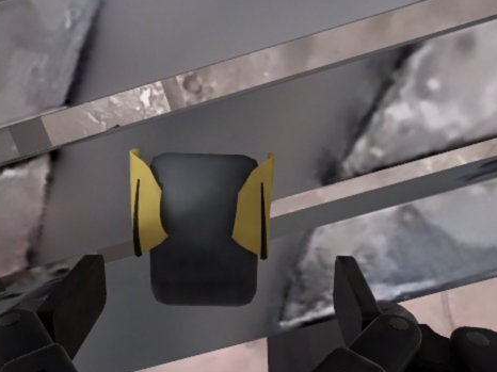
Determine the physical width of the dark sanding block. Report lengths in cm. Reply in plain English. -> About 5.9 centimeters, judging by the image.
